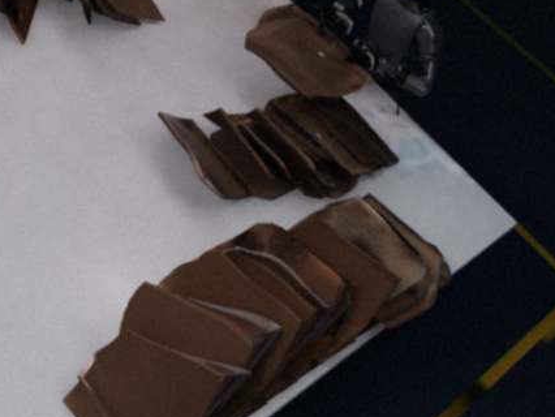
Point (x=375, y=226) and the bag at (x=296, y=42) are 0.75m apart.
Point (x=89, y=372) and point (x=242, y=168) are 0.84m apart.
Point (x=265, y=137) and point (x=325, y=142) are 0.20m apart.
